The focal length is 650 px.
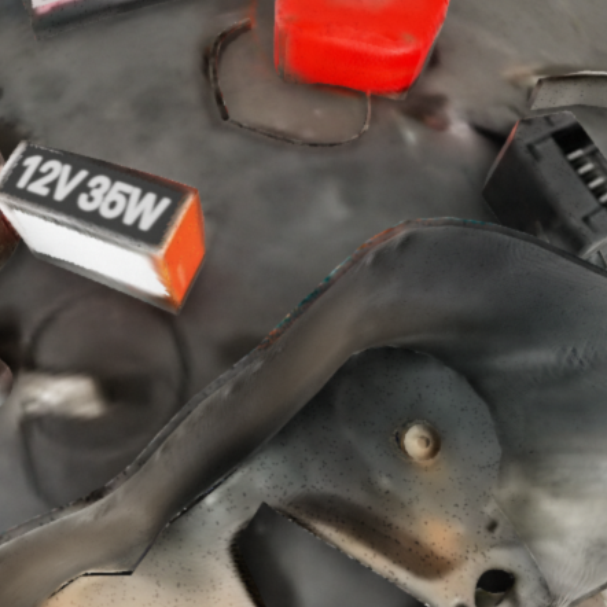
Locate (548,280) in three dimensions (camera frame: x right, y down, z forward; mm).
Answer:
(62, -7, 160)

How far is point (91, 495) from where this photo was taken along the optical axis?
121 mm

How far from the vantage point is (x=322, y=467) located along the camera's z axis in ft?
0.631

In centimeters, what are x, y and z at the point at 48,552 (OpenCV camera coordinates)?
(-5.8, 5.4, 13.1)

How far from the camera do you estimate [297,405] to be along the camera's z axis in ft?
0.660

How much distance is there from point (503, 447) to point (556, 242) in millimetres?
79

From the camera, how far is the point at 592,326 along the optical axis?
0.168 metres

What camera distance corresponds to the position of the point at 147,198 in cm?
19.0

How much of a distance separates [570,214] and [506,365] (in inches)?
2.40

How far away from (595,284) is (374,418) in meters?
0.086

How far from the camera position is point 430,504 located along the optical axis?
7.61 inches

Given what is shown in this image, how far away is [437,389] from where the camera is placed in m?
0.213

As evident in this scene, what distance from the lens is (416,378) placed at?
0.707 feet
